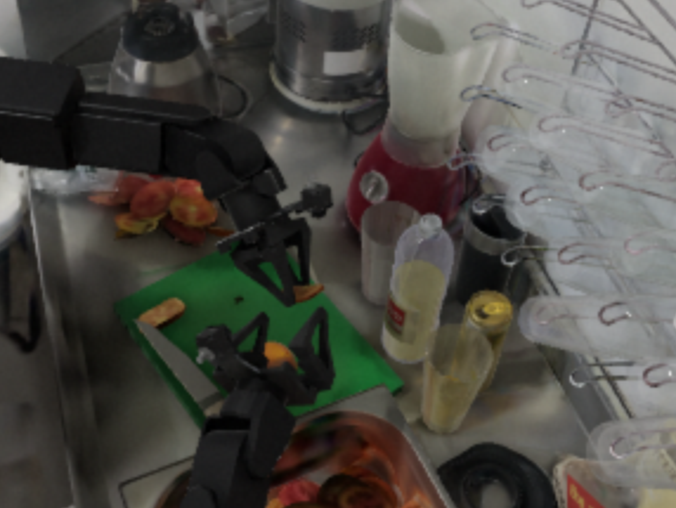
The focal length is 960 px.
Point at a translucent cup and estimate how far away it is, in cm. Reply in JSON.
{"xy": [462, 357], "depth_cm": 121.4}
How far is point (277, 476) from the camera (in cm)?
114.9
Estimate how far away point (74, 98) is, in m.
1.088
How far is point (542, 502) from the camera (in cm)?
116.3
